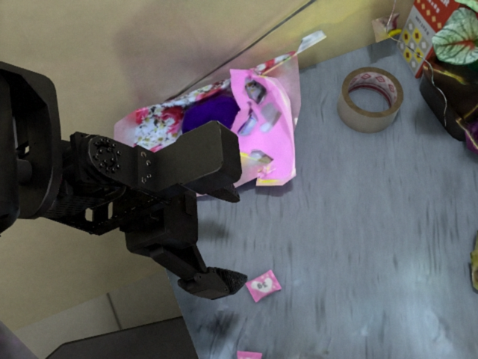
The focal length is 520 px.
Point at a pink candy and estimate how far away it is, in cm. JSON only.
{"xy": [258, 289], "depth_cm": 68.1}
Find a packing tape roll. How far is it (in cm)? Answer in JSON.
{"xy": [395, 91], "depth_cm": 78.3}
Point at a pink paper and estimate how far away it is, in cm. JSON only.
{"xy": [275, 143], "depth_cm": 73.6}
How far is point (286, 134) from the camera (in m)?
0.73
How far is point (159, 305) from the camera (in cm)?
140.2
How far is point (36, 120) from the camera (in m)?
0.40
